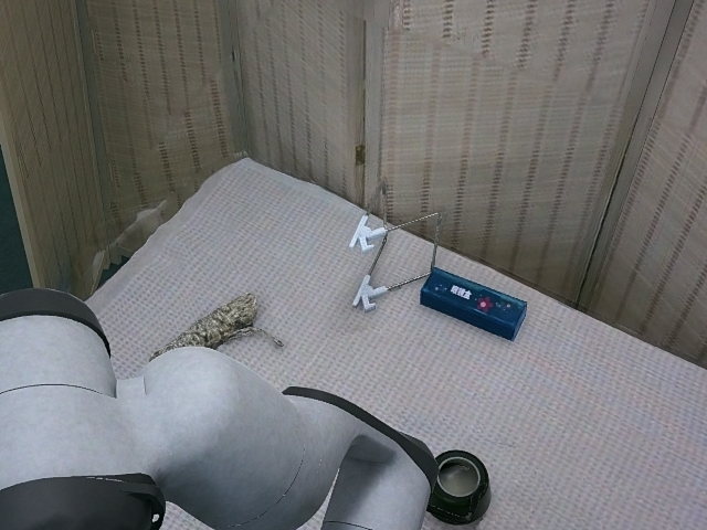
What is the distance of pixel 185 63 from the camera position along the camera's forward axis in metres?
1.842

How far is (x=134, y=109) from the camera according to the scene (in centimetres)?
204.4

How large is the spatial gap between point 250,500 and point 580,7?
0.935 meters

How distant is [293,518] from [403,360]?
0.737m

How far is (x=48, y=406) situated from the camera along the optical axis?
1.677 feet

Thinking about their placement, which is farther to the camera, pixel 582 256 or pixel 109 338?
pixel 582 256

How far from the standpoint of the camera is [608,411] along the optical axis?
1290 millimetres

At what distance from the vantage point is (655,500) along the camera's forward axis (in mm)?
1196

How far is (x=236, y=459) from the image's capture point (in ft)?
1.848

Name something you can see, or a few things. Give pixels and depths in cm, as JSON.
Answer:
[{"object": "dark blue box", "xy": [484, 313], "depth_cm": 136.8}, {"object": "metal wire rack", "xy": [361, 234], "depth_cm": 132.1}]

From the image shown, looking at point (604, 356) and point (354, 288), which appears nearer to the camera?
point (604, 356)

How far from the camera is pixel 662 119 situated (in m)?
1.328

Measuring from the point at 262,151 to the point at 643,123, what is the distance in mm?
830

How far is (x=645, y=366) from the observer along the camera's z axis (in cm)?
134.2

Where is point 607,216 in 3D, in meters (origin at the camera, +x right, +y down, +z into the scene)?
(0.456, -0.087, 1.533)

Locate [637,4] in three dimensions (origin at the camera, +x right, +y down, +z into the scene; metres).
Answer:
(0.407, -0.372, 1.218)

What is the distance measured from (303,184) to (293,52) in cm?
24.5

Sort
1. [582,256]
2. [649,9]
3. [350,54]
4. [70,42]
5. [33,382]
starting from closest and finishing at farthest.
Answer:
[33,382] < [649,9] < [350,54] < [582,256] < [70,42]
